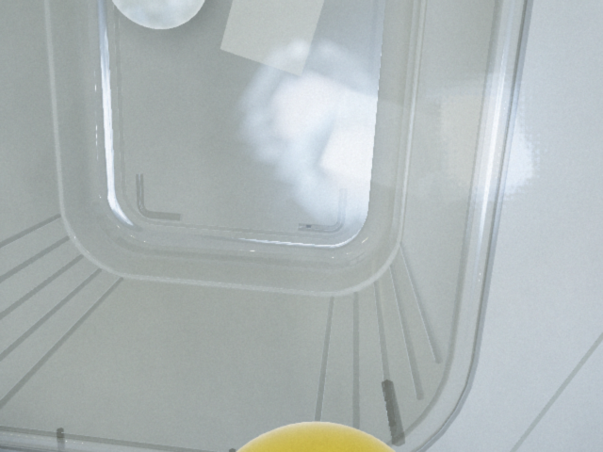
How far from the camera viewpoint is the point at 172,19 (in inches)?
9.06

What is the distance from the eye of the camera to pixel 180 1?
0.224 m

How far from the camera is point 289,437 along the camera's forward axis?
3.51 inches

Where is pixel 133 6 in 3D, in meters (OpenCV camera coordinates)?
(-0.063, -0.082, 0.223)

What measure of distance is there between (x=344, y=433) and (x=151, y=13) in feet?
0.610

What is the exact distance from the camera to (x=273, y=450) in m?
0.087

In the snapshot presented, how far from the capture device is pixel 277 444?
88 mm

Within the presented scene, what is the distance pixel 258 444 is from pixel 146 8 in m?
0.183

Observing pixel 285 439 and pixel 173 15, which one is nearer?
pixel 285 439

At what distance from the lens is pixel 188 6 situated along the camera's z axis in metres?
0.228

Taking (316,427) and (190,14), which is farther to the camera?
(190,14)

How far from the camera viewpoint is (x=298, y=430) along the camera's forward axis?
0.091 m

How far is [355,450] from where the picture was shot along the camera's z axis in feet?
0.283

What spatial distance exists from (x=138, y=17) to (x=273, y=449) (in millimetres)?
190

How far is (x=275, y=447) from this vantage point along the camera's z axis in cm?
8.7

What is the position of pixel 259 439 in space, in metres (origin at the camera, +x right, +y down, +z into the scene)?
(-0.007, 0.033, 0.093)

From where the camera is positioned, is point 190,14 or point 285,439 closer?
point 285,439

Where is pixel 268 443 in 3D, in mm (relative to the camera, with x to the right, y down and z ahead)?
(-5, 32, 89)
